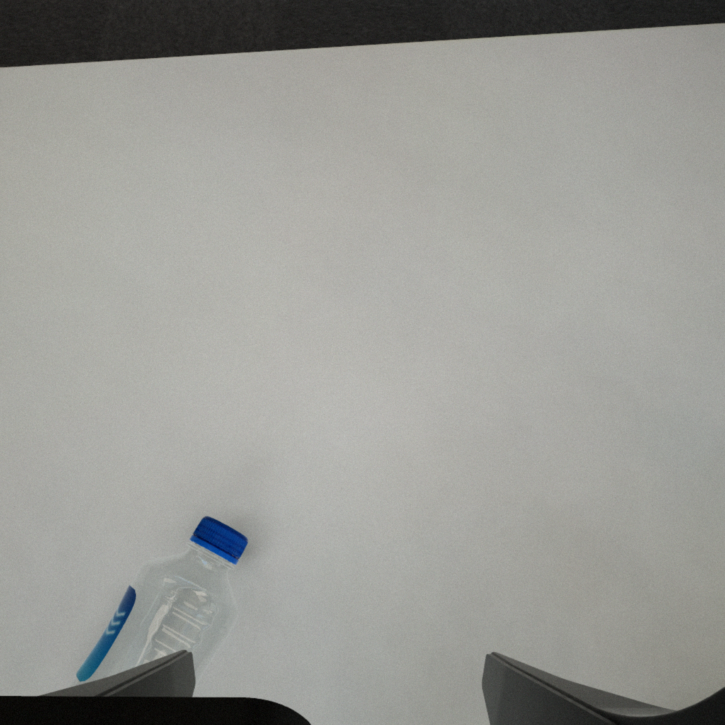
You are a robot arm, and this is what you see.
Operator: farther from camera: the spot at column 709, row 339 or the spot at column 575, row 579?
Robot: The spot at column 709, row 339
Operator: What's the distance to the spot at column 536, row 407 from the camera position?
Robot: 16.9in
Operator: Depth estimate for the spot at column 604, row 328, please.
Robot: 18.1in
Operator: What distance is the spot at column 529, row 219 from the camera at?
Robot: 19.8in
Operator: I'm trying to figure out if the spot at column 93, row 621 or the spot at column 404, row 209 is closer to the camera. Which?
Robot: The spot at column 93, row 621
